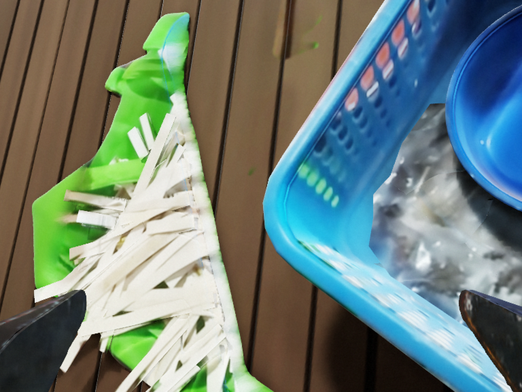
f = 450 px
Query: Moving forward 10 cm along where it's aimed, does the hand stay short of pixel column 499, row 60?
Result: Yep
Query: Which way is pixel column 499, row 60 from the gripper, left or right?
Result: right
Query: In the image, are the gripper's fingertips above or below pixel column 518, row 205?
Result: Below
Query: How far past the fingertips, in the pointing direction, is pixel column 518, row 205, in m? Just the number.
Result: 0.162
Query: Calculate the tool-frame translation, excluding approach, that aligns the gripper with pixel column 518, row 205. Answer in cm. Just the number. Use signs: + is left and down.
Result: [-17.7, 1.9]
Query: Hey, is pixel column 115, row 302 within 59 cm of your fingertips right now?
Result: Yep
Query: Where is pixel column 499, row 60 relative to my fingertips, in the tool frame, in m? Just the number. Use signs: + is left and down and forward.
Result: [-0.197, -0.079, 0.241]
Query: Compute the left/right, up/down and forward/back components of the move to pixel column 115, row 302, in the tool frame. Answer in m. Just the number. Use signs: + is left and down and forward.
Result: [0.138, 0.153, 0.301]
